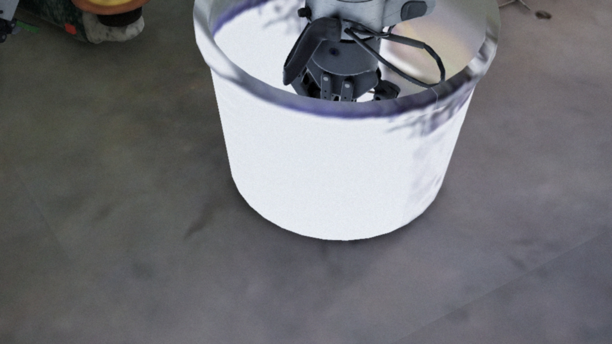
The point at [299, 80] closer than 800 millimetres to the lens? Write 1 for yes and 0 for no. Answer: 0
Tell me how far into the scene the point at [390, 224] sits, measured from the camera. Say it as you would aloud. Answer: one thousand one hundred sixty-five millimetres
Which is farther from the spot the photo was taken from, the point at [65, 5] or the point at [446, 156]? Answer: the point at [65, 5]
What distance is the point at [300, 132] from the camera at? Say it as you would aloud. Answer: one thousand thirty-four millimetres
Along the viewing direction, how far away is the point at [422, 83]? Say it as you would aloud. Answer: one thousand forty-two millimetres
Where along the depth axis is the point at [302, 196], counting from the camera? Say it as you would aloud. Answer: one thousand one hundred fourteen millimetres
Based on this photo, what's the distance between the point at [446, 156] and the point at [300, 132]? Say it as you would aloud. Answer: one hundred ninety-five millimetres
Measure how far the point at [390, 224] and the point at [65, 5] are from each other. Say it as you would aloud. Answer: five hundred eight millimetres
